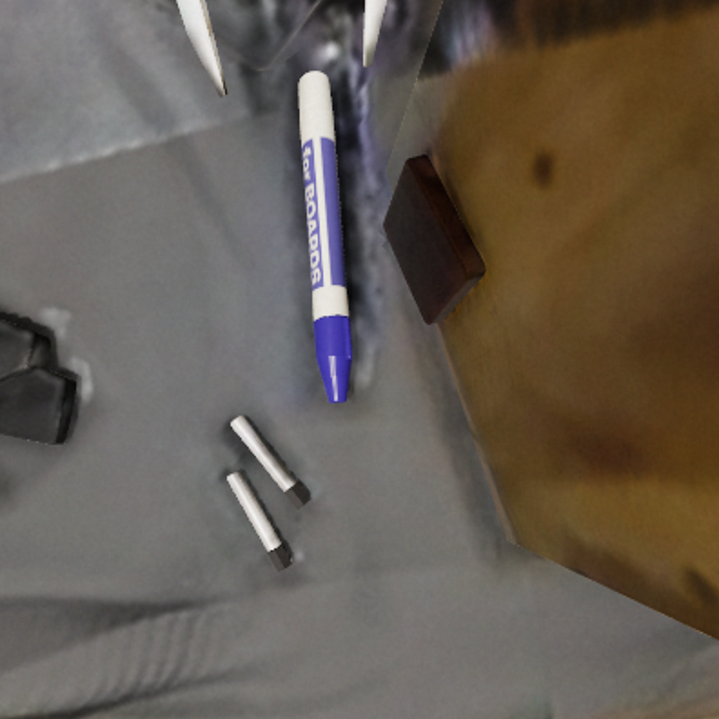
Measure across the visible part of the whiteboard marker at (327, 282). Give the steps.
True span ~ 13.4 cm
Edge pixels: (310, 72), (338, 403)
Apparent span = sqrt((338 - 310)**2 + (403 - 72)**2) = 332 px
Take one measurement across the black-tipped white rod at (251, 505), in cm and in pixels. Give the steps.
True span ~ 4.4 cm
Edge pixels: (233, 472), (286, 568)
Apparent span = sqrt((286 - 233)**2 + (568 - 472)**2) = 110 px
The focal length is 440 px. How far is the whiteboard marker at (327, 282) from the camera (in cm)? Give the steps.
Depth = focal length * true span / apparent span = 440 * 13.4 / 332 = 17.8 cm
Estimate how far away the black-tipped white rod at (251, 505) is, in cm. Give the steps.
Depth = focal length * true span / apparent span = 440 * 4.4 / 110 = 17.6 cm
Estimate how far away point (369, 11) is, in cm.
12.9
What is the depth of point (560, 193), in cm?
9.7
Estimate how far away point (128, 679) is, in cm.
17.5
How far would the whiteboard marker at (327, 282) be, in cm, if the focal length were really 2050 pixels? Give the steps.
Depth = focal length * true span / apparent span = 2050 * 13.4 / 332 = 82.7 cm
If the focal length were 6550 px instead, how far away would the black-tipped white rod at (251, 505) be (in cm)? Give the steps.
Depth = focal length * true span / apparent span = 6550 * 4.4 / 110 = 262.0 cm
